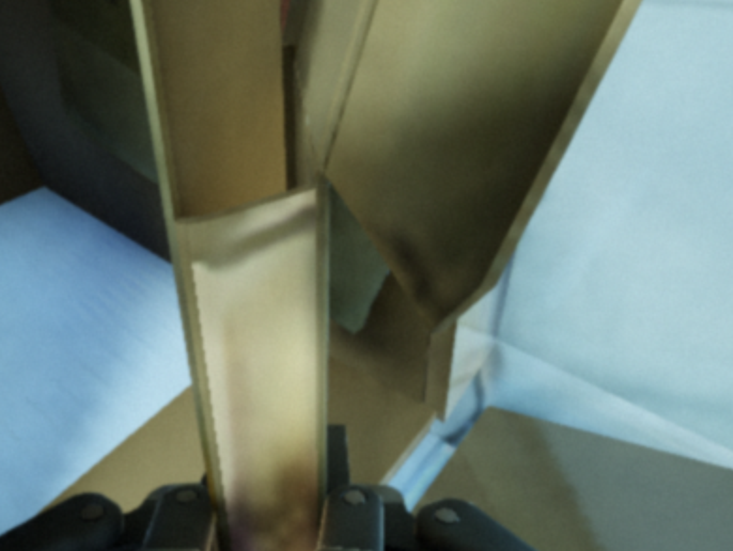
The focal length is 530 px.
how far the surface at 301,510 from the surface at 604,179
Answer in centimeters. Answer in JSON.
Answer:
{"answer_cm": 29.4}
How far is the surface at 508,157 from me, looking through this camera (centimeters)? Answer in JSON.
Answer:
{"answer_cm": 5.5}
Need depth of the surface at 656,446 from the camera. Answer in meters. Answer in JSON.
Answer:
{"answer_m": 0.383}
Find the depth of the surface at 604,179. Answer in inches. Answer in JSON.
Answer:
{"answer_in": 13.3}
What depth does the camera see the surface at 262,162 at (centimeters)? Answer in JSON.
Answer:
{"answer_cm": 14.8}
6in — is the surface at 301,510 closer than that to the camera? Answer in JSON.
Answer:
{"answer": true}
